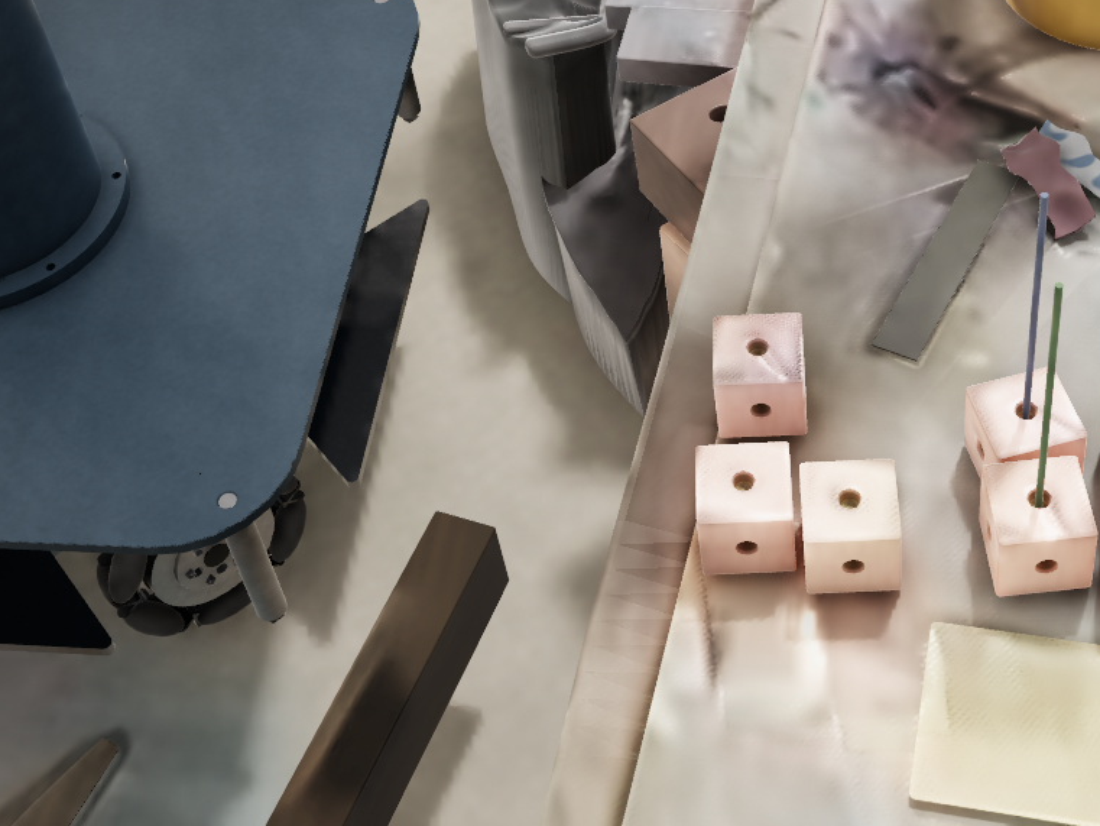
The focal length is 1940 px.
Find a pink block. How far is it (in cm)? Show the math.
Pixel: (1031, 563)
Edge pixels: (1031, 460), (1044, 591)
Span in the image = √((1044 − 1031)² + (591 − 460)²) = 132 px
Real span ≈ 4.0 cm
Distance = focal length × real span / span in the image = 1940 × 4.0 / 132 = 58.8 cm
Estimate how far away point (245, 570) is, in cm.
119.5
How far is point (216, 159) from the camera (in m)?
1.370
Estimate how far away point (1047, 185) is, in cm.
70.4
